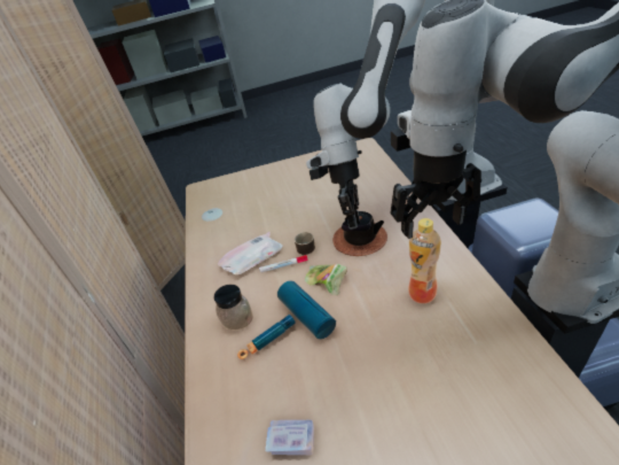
| required jaw opening for the purple box @ [279, 436] | 62 mm |
| depth of the purple box @ [279, 436] | 790 mm |
| the drink bottle @ [423, 291] observed depth | 960 mm |
